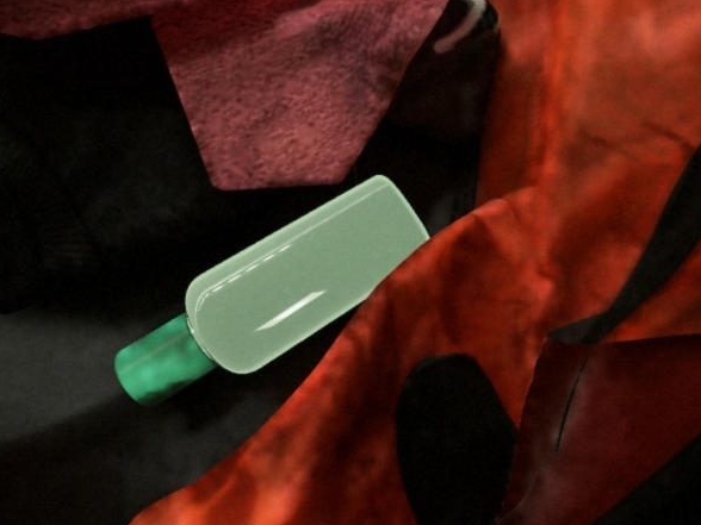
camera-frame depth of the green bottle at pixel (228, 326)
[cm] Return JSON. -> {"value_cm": 13.0}
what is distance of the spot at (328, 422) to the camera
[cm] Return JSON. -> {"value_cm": 7.6}
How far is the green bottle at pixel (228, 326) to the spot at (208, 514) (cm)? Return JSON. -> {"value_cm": 6.9}
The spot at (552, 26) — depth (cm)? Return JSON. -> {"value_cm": 14.0}
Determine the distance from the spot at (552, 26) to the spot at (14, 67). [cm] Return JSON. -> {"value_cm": 19.5}
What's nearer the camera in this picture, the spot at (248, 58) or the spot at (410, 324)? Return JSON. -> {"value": "spot at (410, 324)"}
